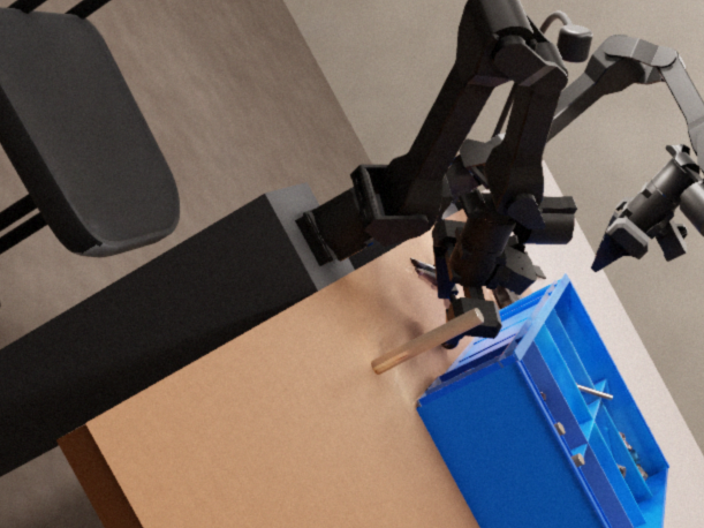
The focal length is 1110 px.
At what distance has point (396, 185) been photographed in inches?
49.48

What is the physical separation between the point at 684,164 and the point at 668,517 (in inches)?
37.55

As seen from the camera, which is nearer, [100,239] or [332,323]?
[332,323]

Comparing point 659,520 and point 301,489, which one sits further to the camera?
point 659,520

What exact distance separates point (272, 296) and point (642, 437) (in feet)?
2.621

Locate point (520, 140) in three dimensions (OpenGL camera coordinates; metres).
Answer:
(0.184, 0.136, -1.210)

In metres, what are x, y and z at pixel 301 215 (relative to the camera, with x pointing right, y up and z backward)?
(-0.060, 0.058, -1.311)

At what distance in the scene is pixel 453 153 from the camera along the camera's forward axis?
120.6 cm

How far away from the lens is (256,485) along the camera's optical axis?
93.1cm

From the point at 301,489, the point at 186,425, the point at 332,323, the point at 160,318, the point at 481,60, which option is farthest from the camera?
the point at 160,318

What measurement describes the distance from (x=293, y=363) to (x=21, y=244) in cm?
113.8

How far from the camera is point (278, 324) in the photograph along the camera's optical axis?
1113mm

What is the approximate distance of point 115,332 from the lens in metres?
1.334

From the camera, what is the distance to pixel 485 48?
1.066 m

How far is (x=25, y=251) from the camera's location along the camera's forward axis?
6.838 ft

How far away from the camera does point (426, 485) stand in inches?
49.05

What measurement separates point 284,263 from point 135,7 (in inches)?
77.73
